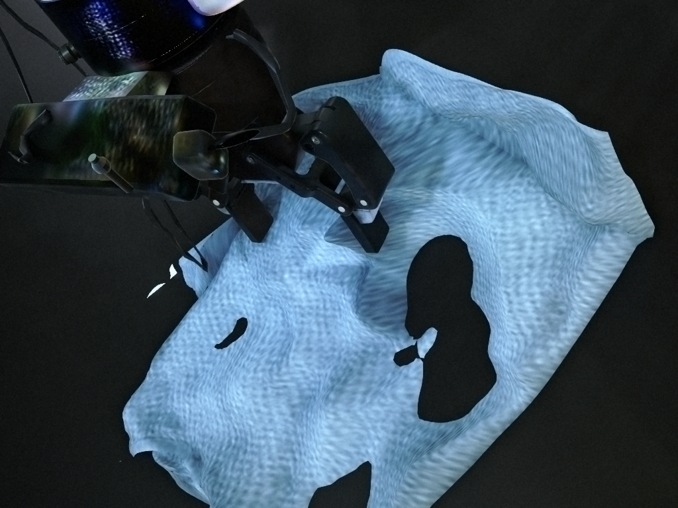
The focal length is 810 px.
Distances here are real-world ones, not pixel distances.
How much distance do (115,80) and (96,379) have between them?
0.249 metres

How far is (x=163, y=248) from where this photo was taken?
23.34 inches

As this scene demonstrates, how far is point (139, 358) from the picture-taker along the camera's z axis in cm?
55.5

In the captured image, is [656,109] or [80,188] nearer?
[80,188]

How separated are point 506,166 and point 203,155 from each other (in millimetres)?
279

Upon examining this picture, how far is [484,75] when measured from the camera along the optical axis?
23.06 inches

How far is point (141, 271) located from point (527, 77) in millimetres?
309

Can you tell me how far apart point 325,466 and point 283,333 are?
0.092 m

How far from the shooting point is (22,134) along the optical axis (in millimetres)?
388

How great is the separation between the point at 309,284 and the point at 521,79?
211 mm

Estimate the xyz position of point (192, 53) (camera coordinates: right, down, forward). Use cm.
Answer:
(-7.1, -9.7, 39.2)

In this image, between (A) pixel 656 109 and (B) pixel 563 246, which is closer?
(B) pixel 563 246

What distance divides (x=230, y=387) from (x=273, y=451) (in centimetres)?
4.7

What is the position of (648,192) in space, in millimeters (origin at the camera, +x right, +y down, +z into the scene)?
(193, -39, 508)

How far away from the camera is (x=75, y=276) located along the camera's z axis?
0.603 m

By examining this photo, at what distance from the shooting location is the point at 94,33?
1.197ft

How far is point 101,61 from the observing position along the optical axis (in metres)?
0.379

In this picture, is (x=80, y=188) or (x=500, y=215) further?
(x=500, y=215)

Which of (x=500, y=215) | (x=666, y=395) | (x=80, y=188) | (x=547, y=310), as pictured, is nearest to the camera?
(x=80, y=188)

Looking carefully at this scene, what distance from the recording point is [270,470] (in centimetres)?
48.0

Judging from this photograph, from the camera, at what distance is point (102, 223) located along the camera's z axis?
2.034 ft

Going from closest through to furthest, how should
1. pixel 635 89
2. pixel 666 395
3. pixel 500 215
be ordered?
pixel 666 395 → pixel 500 215 → pixel 635 89

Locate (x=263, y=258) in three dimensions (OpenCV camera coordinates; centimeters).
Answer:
(-5.0, 0.3, 54.1)
